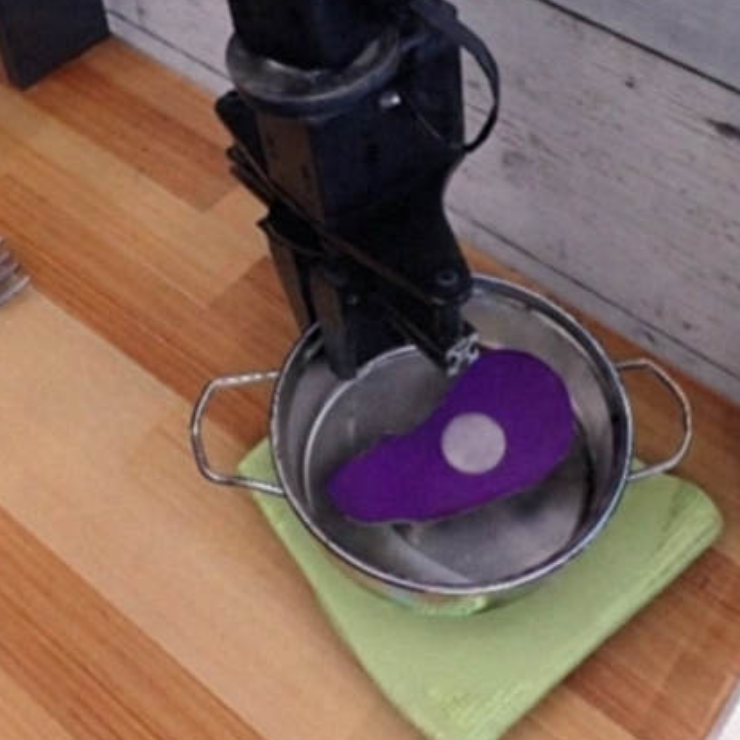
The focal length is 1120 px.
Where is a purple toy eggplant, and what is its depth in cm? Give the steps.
Location: (477, 448)
Edges: (374, 526), (560, 379)
Size in pixels = sqrt((560 - 374)**2 + (526 - 379)**2) = 237 px
True size ~ 6.4 cm
Distance = focal length * true size / size in pixels = 1120 * 6.4 / 237 = 30.2 cm
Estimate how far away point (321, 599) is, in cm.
30.0
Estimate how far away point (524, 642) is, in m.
0.291
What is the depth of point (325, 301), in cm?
28.8
